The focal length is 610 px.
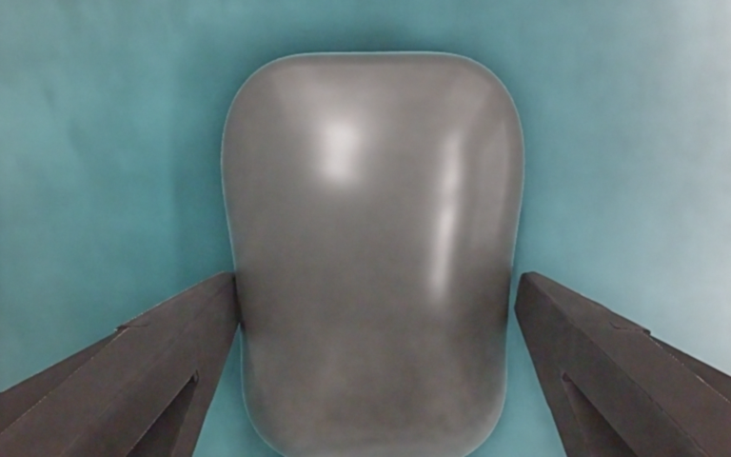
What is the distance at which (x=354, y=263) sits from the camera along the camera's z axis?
11.4 cm

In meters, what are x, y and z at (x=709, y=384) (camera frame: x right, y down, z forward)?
(0.050, 0.023, 0.089)

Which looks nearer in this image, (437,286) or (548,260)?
(437,286)

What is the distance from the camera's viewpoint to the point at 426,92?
114 mm

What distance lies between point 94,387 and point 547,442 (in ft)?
0.416

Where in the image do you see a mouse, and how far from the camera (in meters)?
[391, 195], 0.112 meters

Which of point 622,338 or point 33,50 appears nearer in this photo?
point 622,338

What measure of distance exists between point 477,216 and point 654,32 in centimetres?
6.4

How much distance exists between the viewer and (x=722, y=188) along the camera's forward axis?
0.485 feet

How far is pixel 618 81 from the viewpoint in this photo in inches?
5.53

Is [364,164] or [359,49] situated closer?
[364,164]

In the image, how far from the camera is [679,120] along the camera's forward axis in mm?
143

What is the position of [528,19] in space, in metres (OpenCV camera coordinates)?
(0.036, -0.047, 0.137)

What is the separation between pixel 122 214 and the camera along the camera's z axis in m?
0.151

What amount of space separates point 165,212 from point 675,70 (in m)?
0.125

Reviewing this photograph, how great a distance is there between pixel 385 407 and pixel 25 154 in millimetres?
104

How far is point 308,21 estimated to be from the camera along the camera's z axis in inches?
5.40

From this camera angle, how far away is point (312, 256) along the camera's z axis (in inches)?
4.51
